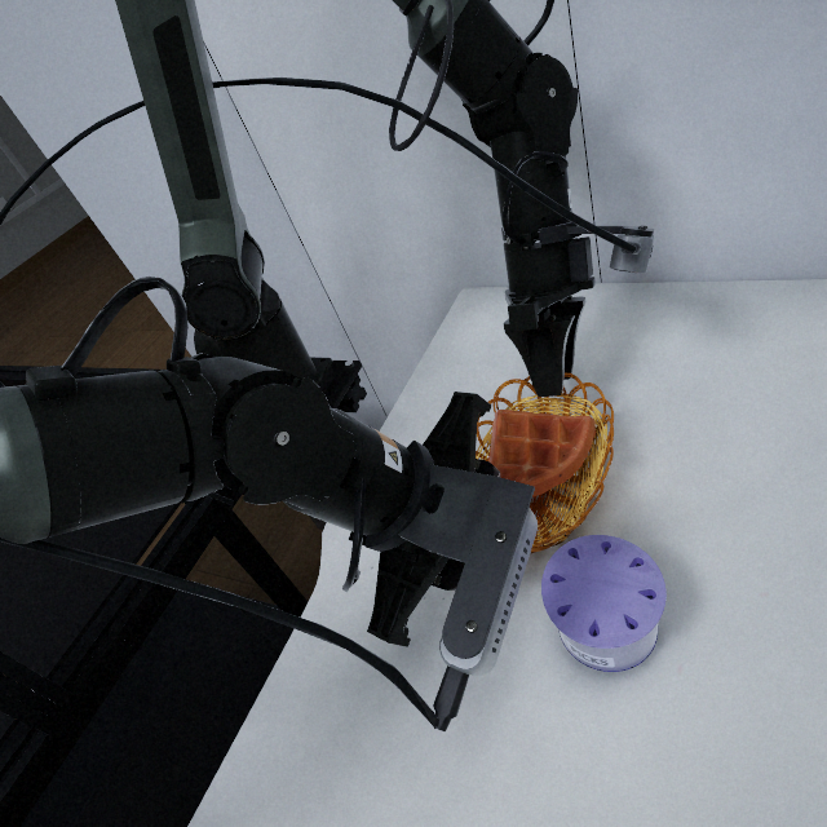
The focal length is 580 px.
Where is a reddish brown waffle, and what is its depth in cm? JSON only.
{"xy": [558, 443], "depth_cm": 46.6}
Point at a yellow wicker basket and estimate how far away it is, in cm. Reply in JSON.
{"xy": [571, 517], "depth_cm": 46.2}
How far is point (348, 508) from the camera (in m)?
0.296
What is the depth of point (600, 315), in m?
0.646
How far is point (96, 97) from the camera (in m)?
0.776
